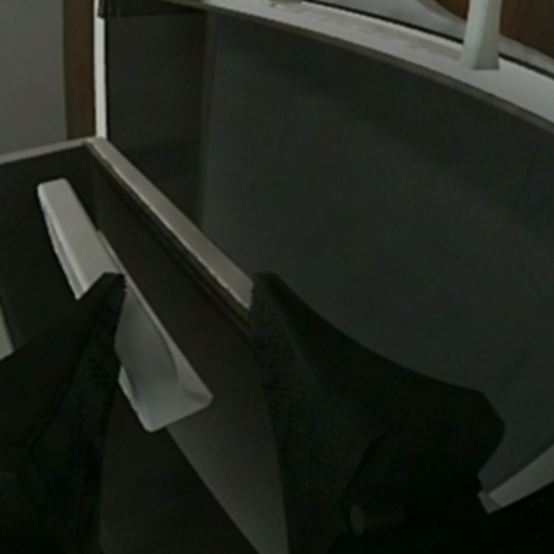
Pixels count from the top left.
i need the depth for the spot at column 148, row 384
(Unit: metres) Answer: The camera is 0.097 m from the spot at column 148, row 384.
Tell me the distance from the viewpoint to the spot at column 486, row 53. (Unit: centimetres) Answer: Approximately 9.3 cm.
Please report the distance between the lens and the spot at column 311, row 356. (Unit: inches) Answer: Depth: 2.8 in.
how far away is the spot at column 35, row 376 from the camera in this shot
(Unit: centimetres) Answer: Depth: 5.6 cm.
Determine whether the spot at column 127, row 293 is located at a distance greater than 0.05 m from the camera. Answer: yes
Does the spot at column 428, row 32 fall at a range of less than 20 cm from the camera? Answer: yes
